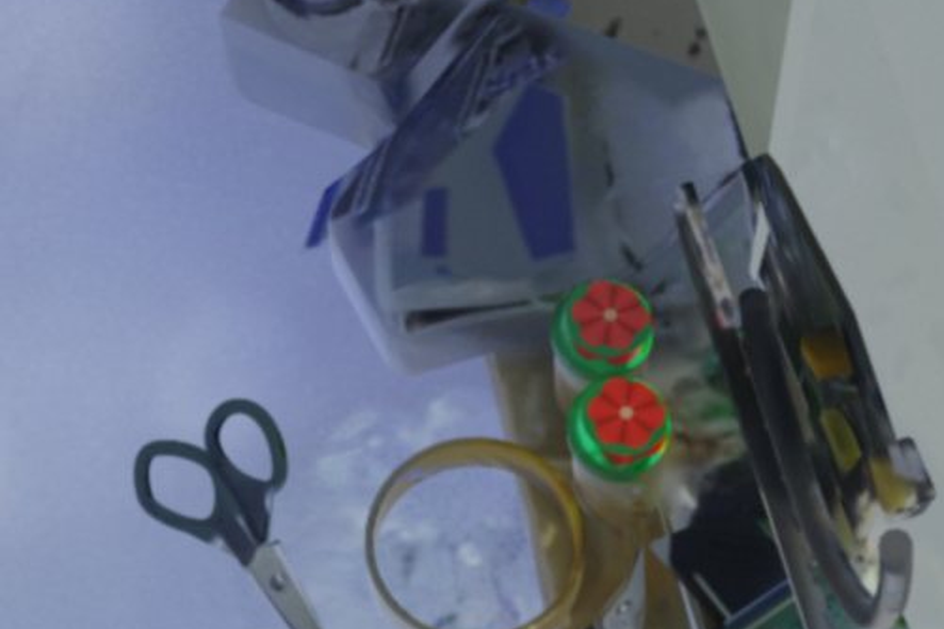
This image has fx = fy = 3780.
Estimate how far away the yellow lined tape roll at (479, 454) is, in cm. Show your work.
Physical size ≈ 8.4 cm
Edges: (365, 549), (583, 549)
Size in the image = 583 - 365 = 218 px
Depth = focal length × physical size / size in the image = 3780 × 8.4 / 218 = 145.7 cm
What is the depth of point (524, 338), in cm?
150.7
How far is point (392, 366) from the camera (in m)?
1.501
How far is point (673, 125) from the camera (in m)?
1.497
